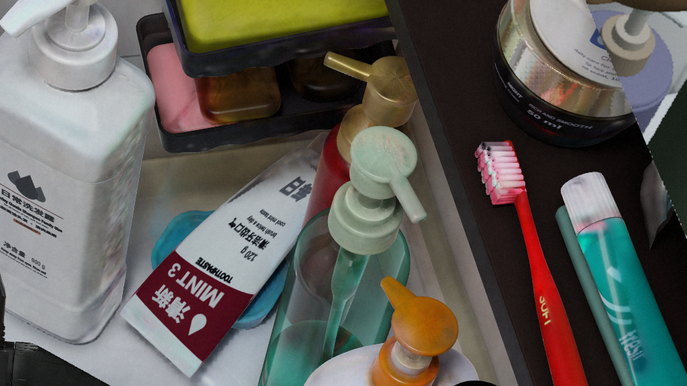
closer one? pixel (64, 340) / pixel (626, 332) pixel (626, 332)
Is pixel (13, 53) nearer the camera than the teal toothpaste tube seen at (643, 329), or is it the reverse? teal toothpaste tube seen at (643, 329)
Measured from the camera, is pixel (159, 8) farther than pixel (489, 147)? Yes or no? Yes.
